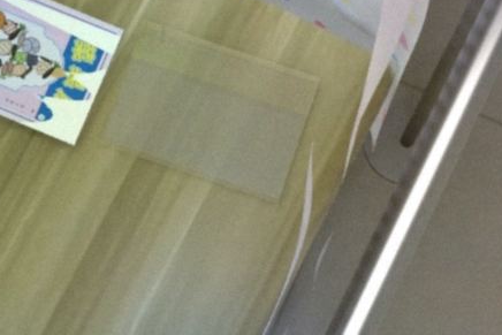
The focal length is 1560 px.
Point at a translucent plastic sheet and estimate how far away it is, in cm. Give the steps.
Pixel: (199, 97)
Edges: (122, 81), (299, 141)
Span in pixels = √((299 − 122)² + (141 − 81)²) = 187 px
Actual span ≈ 21.2 cm
Depth = focal length × actual span / span in pixels = 1560 × 21.2 / 187 = 176.9 cm
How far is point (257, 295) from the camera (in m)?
1.717
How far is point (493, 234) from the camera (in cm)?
247.9
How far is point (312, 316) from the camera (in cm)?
244.5
